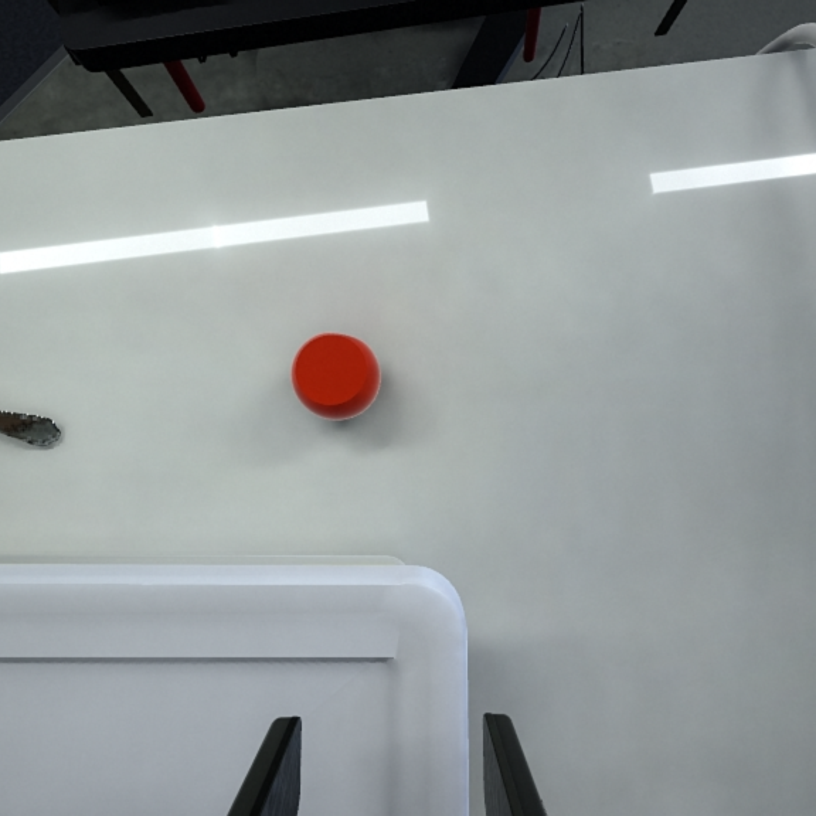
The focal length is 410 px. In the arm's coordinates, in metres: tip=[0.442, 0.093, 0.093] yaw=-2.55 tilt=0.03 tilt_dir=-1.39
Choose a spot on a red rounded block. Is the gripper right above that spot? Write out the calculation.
Red rounded block: pixel (347, 373)
Where the gripper would land: (396, 655)
Offset right in the picture ≈ -0.030 m
Offset up in the picture ≈ 0.118 m
Picture right, in the arm's axes = (cos(yaw), sin(yaw)) = (cos(-2.55), sin(-2.55)) = (-0.830, -0.558)
Picture up, in the arm's axes = (-sin(yaw), cos(yaw)) = (0.558, -0.830)
Move = offset right × picture right + offset up × picture up = -0.030 × (-0.830, -0.558) + 0.118 × (0.558, -0.830) = (0.091, -0.081) m
New position = tip + move = (0.442, 0.093) + (0.091, -0.081) = (0.533, 0.012) m
Length of the move = √(0.091² + (-0.081)²) = 0.122 m
Lined up (within 0.02 m)? 0.122 ≥ 0.02, so no
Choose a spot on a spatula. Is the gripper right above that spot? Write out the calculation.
Spatula: pixel (44, 435)
Where the gripper would land: (396, 655)
Offset right in the picture ≈ -0.237 m
Offset up in the picture ≈ 0.083 m
Picture right, in the arm's axes = (cos(yaw), sin(yaw)) = (cos(-2.55), sin(-2.55)) = (-0.830, -0.558)
Picture up, in the arm's axes = (-sin(yaw), cos(yaw)) = (0.558, -0.830)
Move = offset right × picture right + offset up × picture up = -0.237 × (-0.830, -0.558) + 0.083 × (0.558, -0.830) = (0.243, 0.063) m
New position = tip + move = (0.442, 0.093) + (0.243, 0.063) = (0.685, 0.156) m
Length of the move = √(0.243² + 0.063²) = 0.251 m
Lined up (within 0.02 m)? 0.251 ≥ 0.02, so no
